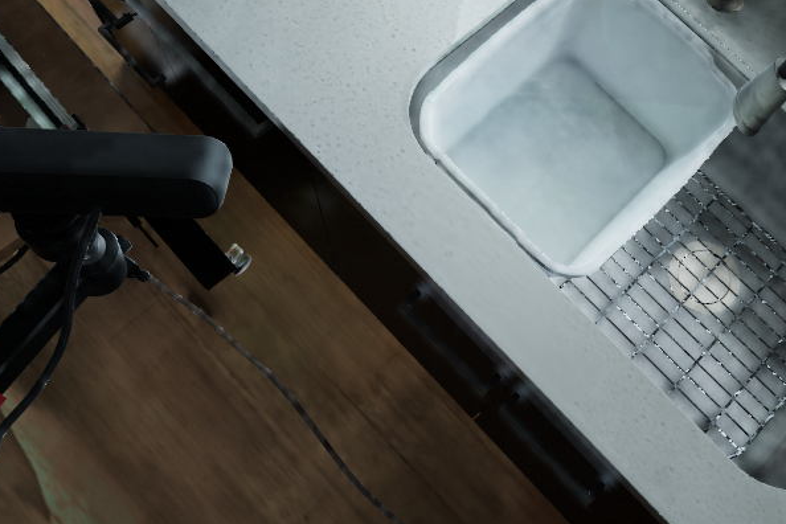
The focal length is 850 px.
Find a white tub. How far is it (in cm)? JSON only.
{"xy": [567, 91], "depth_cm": 133.7}
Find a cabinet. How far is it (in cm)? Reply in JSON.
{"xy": [451, 356], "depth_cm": 117.0}
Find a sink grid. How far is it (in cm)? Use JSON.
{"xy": [708, 420], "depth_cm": 118.1}
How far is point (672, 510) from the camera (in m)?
0.919
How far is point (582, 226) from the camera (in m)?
1.258
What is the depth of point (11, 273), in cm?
179.5
